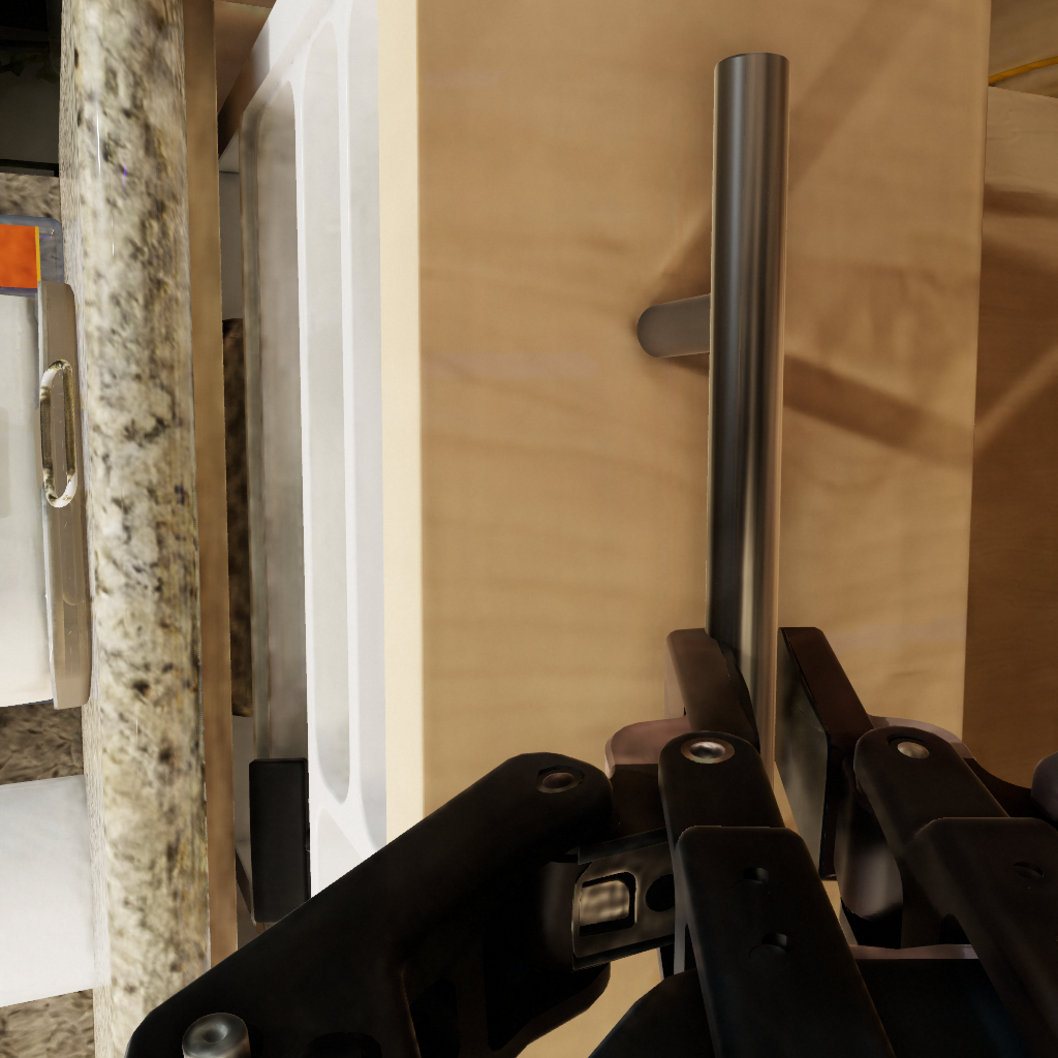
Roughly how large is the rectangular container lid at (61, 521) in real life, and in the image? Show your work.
Physical size ≈ 19.2 cm
Opposite edges: (50, 281), (71, 707)
Apparent size = √((71 - 50)² + (707 - 281)²) = 427 px
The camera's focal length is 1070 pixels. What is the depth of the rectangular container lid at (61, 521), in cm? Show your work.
Distance from the camera = focal length · physical size / apparent size = 1070 · 19.2 / 427 = 48.1 cm
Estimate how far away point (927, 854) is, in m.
0.10
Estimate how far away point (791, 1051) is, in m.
0.08
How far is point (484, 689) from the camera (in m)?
0.18
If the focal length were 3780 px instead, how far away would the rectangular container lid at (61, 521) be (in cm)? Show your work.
Distance from the camera = focal length · physical size / apparent size = 3780 · 19.2 / 427 = 170.0 cm
